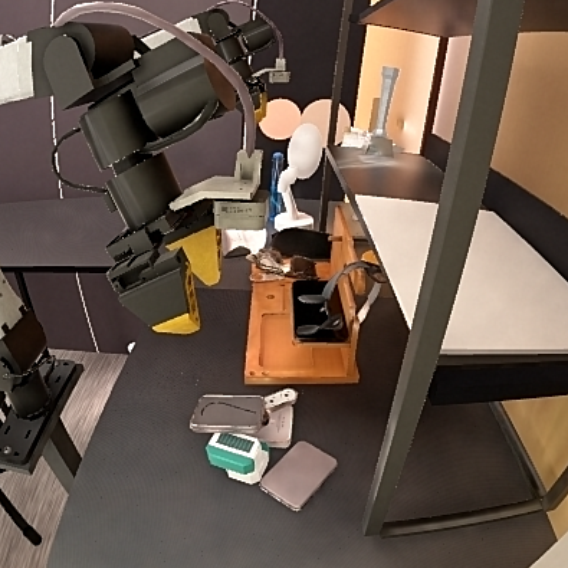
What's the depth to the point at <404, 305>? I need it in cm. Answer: Depth: 33.1 centimetres.
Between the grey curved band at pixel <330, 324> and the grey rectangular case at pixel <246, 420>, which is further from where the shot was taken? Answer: The grey curved band sits farther back.
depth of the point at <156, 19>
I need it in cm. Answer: Close to 20.8 centimetres.
